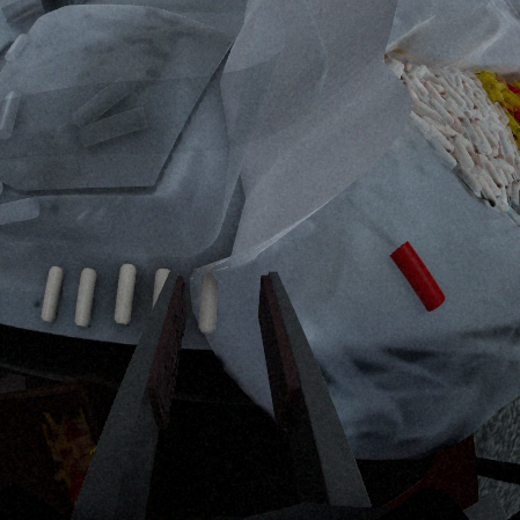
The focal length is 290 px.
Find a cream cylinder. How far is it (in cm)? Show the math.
Position in the image: (204, 314)
Opposite edges: (206, 332), (210, 272)
Apparent size = sqrt((210 - 206)^2 + (332 - 272)^2) = 60 px
Real size: about 3.1 cm
Depth = focal length * real size / apparent size = 290 * 3.1 / 60 = 15.0 cm
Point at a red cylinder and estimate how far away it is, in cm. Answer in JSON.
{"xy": [422, 276], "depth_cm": 14.0}
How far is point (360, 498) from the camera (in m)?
0.031
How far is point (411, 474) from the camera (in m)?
0.323
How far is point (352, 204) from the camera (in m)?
0.173
